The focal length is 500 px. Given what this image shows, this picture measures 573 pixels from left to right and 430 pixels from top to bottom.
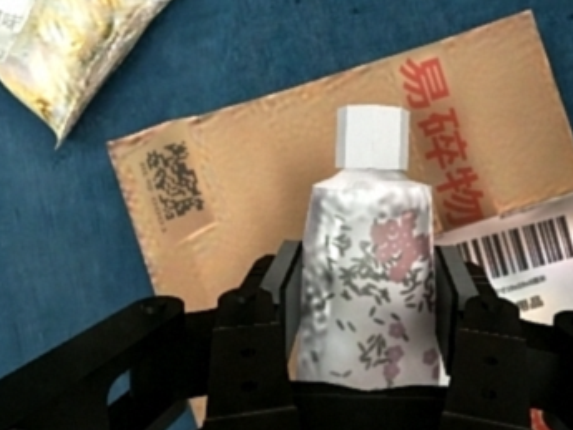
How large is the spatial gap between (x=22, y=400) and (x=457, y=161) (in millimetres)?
163

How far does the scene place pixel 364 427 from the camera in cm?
7.8

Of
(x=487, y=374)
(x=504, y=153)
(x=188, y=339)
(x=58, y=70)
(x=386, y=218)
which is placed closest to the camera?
(x=487, y=374)

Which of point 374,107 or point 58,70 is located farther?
point 58,70

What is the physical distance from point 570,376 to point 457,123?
0.121 meters

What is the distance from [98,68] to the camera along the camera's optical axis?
0.278 m

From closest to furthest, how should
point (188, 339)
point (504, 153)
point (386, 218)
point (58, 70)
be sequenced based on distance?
1. point (188, 339)
2. point (386, 218)
3. point (504, 153)
4. point (58, 70)

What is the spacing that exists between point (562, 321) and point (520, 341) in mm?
23

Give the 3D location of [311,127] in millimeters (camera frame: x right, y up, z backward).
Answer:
(11, 36, -204)

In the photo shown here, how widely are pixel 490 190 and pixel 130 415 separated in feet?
0.496

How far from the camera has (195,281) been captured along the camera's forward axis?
217mm

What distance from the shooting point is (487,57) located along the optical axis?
19.1 centimetres

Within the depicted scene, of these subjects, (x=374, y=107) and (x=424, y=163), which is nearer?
(x=374, y=107)

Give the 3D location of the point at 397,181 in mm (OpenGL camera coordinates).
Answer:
(31, 9, -137)

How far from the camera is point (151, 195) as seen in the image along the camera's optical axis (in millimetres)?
217

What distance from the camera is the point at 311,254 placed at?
0.147 m

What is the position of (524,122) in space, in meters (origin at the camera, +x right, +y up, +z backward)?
(0.098, 0.038, -0.192)

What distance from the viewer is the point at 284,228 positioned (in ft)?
0.688

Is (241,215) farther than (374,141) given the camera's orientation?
Yes

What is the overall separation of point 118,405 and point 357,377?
6.2cm

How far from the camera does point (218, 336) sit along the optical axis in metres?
0.093

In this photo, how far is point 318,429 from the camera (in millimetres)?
78

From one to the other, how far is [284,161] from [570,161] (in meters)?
0.119
